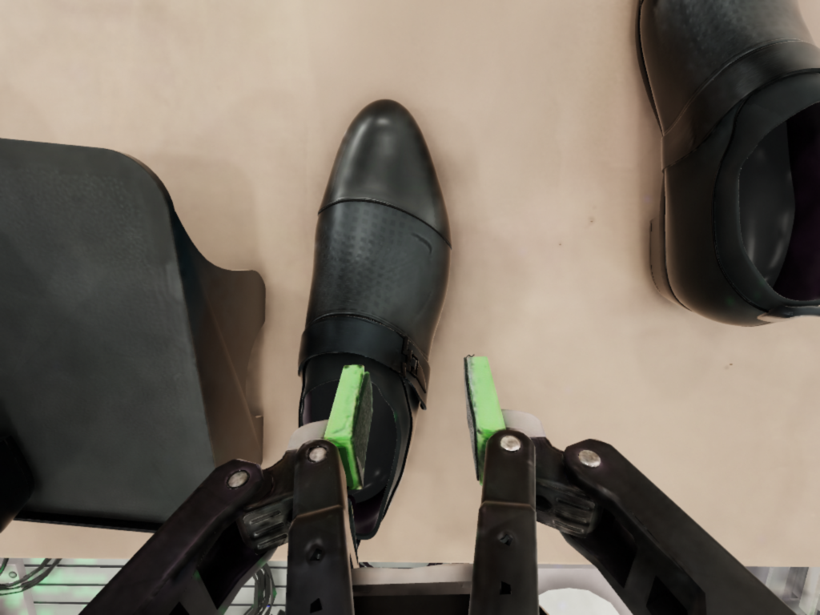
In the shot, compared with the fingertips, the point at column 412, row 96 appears higher.
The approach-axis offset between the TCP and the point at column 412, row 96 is 19.2cm.
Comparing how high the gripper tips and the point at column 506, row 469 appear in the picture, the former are higher.
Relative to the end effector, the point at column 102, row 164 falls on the left.
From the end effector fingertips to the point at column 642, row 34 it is 26.1cm.
